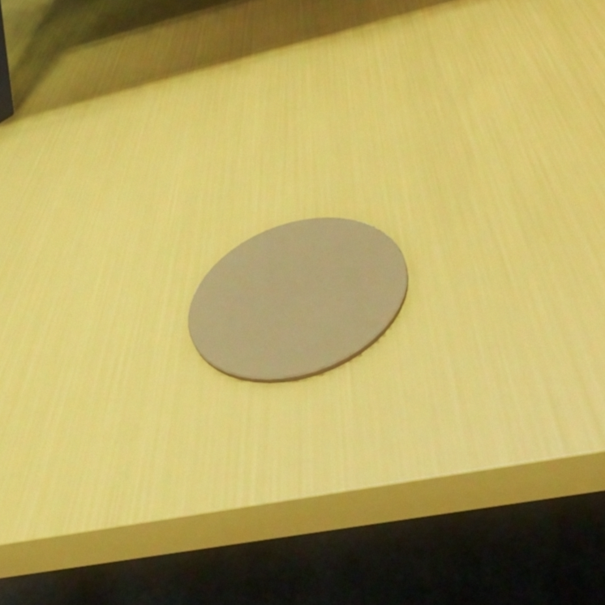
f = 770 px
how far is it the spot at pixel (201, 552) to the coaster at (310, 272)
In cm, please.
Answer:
roughly 87.8 centimetres
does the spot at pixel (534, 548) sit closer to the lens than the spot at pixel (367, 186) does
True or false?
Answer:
false
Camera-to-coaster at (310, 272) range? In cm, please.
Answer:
roughly 36.6 centimetres
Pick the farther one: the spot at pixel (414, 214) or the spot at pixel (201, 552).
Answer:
the spot at pixel (201, 552)
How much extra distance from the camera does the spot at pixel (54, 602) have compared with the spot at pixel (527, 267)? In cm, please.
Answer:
roughly 81.4 centimetres
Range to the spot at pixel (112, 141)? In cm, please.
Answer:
roughly 52.8 centimetres
